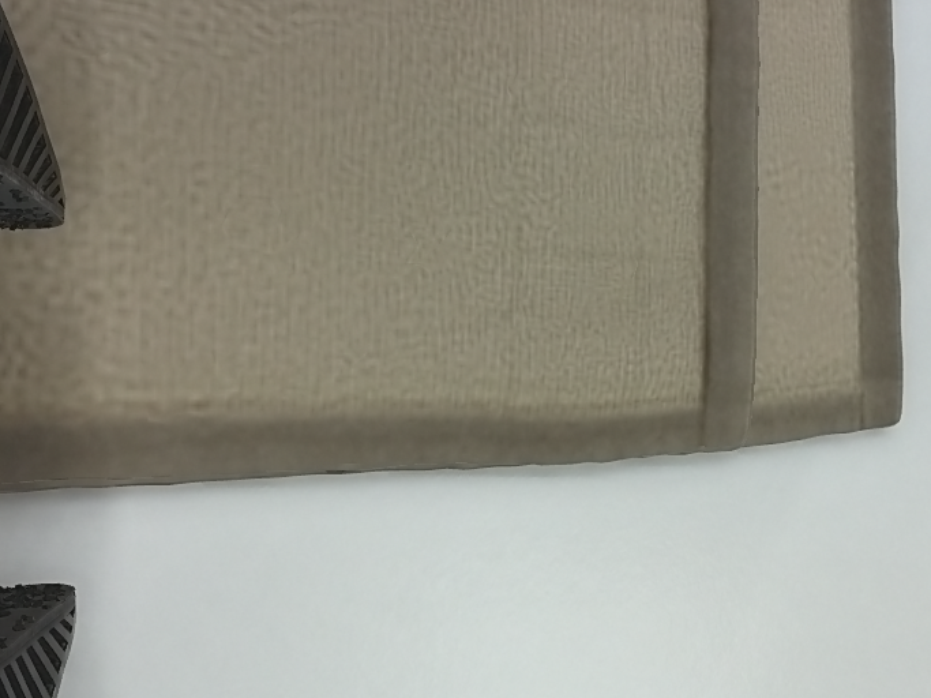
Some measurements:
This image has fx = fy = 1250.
How far must the fingertips go to be at the surface at (325, 285)? No need to be exact. Answer: 6 cm
Is the gripper's aim off the surface at (92, 252) by no more than 4 cm? Answer yes or no. Answer: yes
what depth is the surface at (92, 252) at
No need to be exact. Answer: 21 cm
